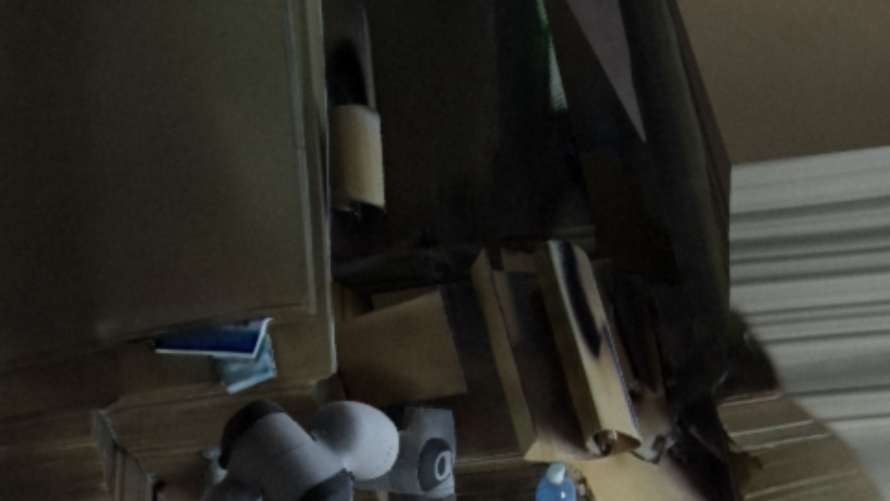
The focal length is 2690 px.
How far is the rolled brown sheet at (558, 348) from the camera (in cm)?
449.1
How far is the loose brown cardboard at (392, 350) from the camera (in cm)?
457.6
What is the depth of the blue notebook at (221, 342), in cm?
428.4
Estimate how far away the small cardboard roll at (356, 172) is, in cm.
446.1
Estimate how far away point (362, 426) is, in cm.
386.9
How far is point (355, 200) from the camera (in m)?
4.39
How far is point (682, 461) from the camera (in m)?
4.49
